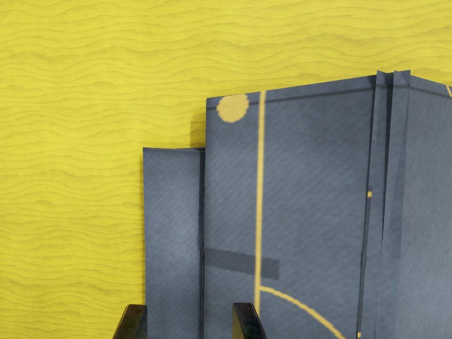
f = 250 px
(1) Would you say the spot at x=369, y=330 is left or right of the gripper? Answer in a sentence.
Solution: Relative to the end effector, the spot at x=369, y=330 falls on the right.
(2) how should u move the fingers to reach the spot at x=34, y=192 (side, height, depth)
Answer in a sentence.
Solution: In gripper coordinates, the offset from the fingertips to the spot at x=34, y=192 is 4 inches left, 2 inches up and 3 inches forward.
